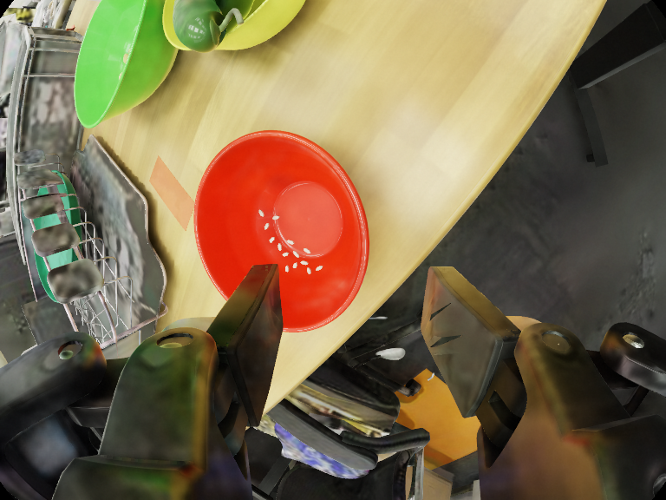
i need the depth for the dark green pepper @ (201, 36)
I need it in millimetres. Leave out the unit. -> 103
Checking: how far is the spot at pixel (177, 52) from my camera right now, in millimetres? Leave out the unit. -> 187
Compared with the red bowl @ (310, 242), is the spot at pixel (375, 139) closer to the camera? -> Yep.
